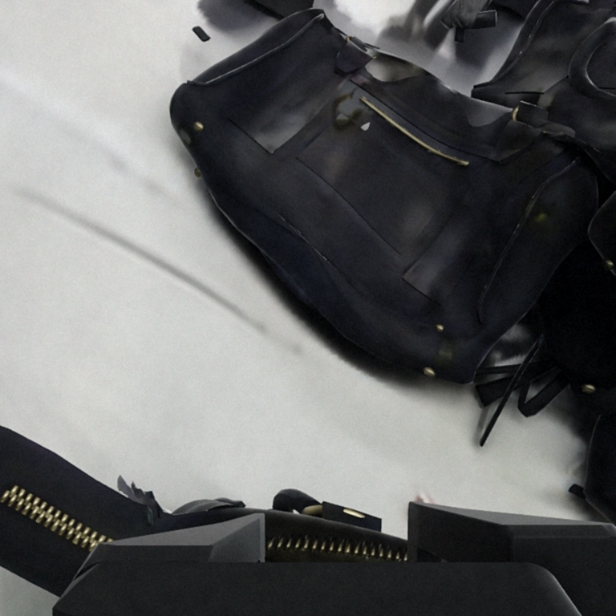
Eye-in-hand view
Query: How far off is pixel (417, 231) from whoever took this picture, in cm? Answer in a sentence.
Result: The camera is separated from pixel (417, 231) by 51.5cm.
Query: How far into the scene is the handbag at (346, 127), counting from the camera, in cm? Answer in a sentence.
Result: The distance between the lens and the handbag at (346, 127) is 53.4cm.
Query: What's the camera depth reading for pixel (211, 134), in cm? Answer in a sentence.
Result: By my estimate, pixel (211, 134) is 47.7cm from the camera.
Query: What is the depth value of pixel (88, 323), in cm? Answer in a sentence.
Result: In camera coordinates, pixel (88, 323) has a depth of 47.1cm.
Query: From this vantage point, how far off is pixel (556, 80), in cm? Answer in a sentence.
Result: Pixel (556, 80) has a depth from the camera of 51.9cm.
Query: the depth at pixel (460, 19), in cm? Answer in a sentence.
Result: The camera depth at pixel (460, 19) is 54.7cm.
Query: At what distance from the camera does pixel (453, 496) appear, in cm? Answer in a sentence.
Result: The camera depth at pixel (453, 496) is 48.5cm.
